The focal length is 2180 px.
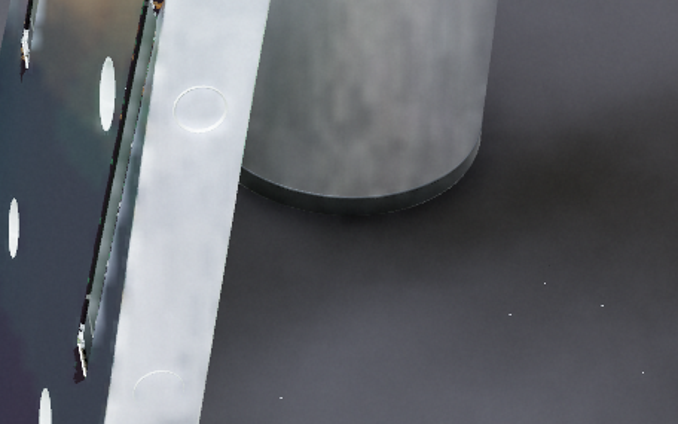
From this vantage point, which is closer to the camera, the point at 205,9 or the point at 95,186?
the point at 205,9

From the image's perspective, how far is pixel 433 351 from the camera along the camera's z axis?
657mm

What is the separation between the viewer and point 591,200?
0.714m

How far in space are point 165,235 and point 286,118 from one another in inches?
9.44

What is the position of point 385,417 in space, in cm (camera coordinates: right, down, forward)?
(1.4, 6.0, 63.6)

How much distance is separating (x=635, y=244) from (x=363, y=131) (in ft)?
0.318

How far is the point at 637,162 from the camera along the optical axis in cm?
72.9

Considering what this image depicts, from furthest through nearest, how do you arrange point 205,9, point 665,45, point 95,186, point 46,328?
1. point 665,45
2. point 46,328
3. point 95,186
4. point 205,9

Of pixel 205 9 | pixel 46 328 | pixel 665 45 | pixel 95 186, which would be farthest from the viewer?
pixel 665 45

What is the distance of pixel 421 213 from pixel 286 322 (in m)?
0.068

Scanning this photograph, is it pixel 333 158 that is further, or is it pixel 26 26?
pixel 333 158

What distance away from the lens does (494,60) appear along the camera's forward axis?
2.516 ft

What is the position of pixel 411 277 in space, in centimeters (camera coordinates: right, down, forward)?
(2.3, 2.0, 68.1)

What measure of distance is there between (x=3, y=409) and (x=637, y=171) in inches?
9.63

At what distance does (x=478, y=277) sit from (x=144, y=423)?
0.777 ft

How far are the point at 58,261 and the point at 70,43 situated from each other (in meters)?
0.052

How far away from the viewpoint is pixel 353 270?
2.237 ft

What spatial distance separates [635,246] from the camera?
2.290ft

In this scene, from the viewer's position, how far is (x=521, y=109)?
747 millimetres

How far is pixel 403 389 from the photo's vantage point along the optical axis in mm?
645

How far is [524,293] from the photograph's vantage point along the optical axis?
678mm

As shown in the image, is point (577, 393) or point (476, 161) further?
point (476, 161)

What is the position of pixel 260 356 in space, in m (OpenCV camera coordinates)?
(-0.023, 0.043, 0.651)
